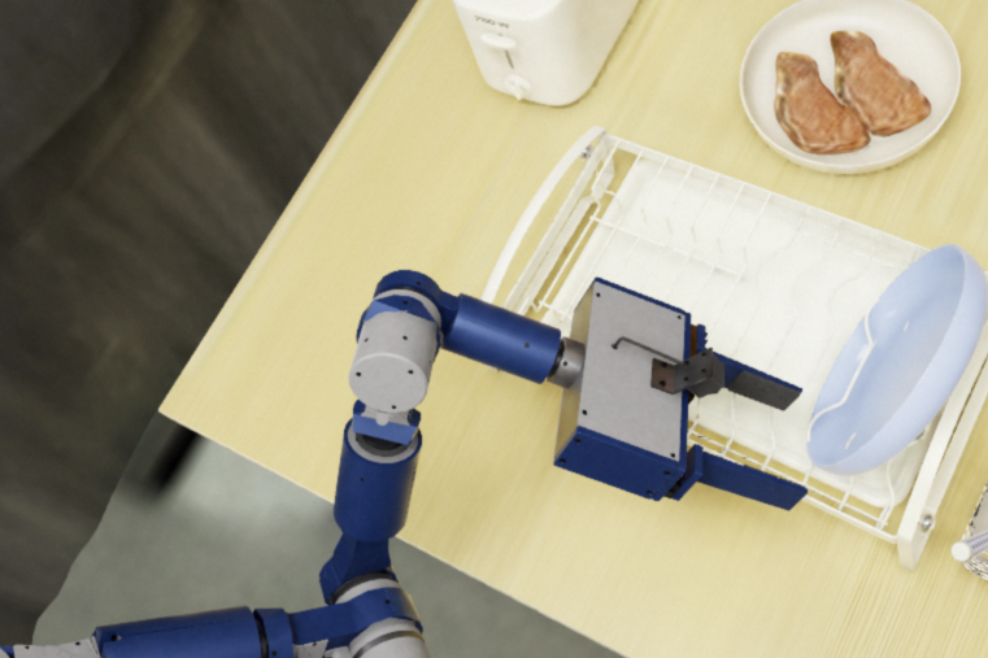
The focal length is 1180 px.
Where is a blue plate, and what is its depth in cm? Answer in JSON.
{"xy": [938, 309], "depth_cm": 98.6}
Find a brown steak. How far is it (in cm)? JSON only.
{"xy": [858, 68], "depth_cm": 118.9}
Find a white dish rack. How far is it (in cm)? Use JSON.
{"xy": [558, 171], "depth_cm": 110.3}
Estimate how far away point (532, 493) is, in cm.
111.3
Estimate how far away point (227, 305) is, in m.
1.293
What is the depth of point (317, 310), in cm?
126.1
